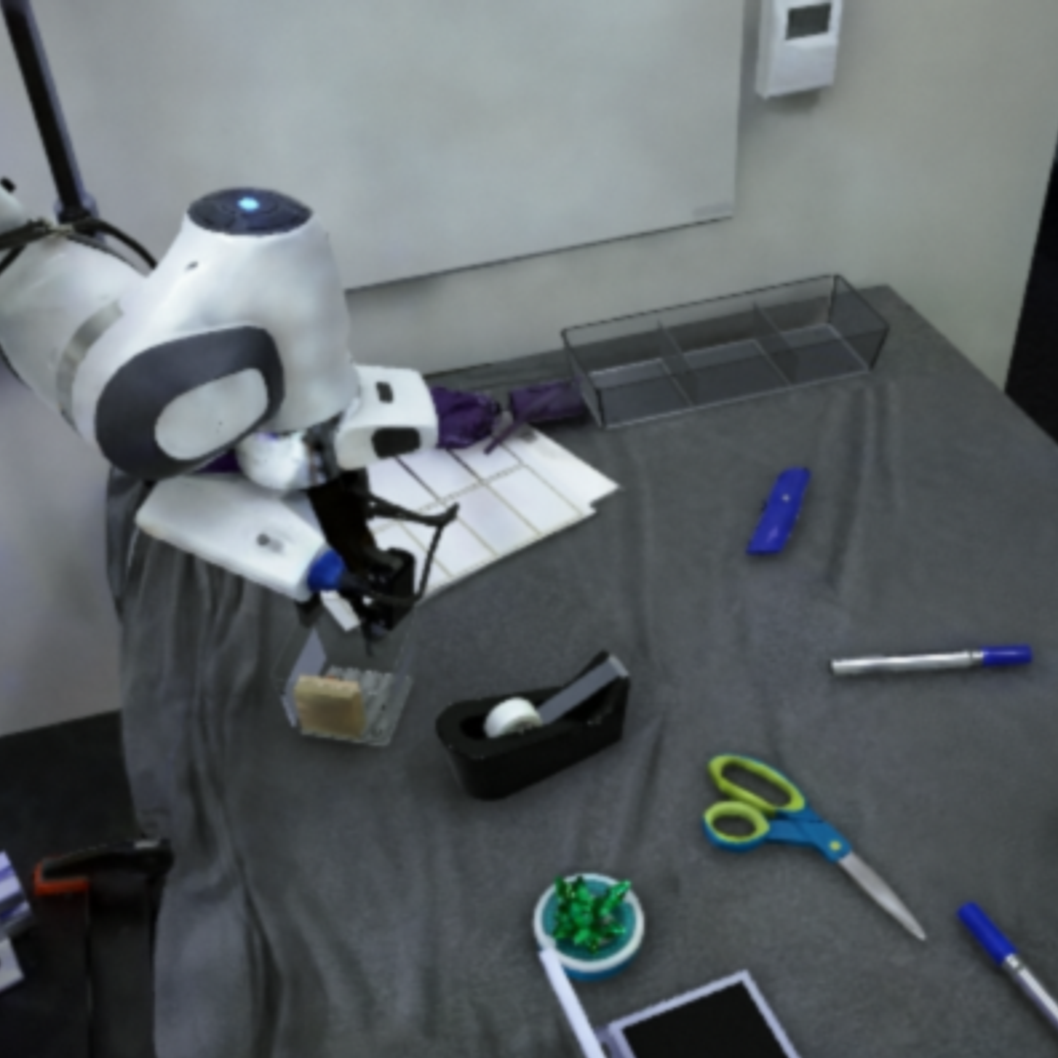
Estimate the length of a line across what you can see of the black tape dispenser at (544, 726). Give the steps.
Actual size ≈ 15.0 cm
Endpoints: (449, 761), (627, 697)
Apparent size = √((627 − 449)² + (761 − 697)²) = 189 px
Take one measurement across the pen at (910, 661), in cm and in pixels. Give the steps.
Actual size ≈ 12.7 cm
Endpoints: (828, 667), (982, 657)
Apparent size = √((982 − 828)² + (667 − 657)²) = 154 px
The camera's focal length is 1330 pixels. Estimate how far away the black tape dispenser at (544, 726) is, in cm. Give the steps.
Depth = focal length × actual size ÷ apparent size = 1330 × 15.0 ÷ 189 = 105.6 cm
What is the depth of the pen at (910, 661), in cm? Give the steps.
Depth = focal length × actual size ÷ apparent size = 1330 × 12.7 ÷ 154 = 109.7 cm
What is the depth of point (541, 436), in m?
1.406
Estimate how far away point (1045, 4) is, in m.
1.417
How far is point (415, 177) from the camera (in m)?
1.363
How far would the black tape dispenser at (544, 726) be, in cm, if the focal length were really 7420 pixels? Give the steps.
Depth = focal length × actual size ÷ apparent size = 7420 × 15.0 ÷ 189 = 588.9 cm
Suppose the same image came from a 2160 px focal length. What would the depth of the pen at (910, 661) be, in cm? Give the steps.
Depth = focal length × actual size ÷ apparent size = 2160 × 12.7 ÷ 154 = 178.1 cm
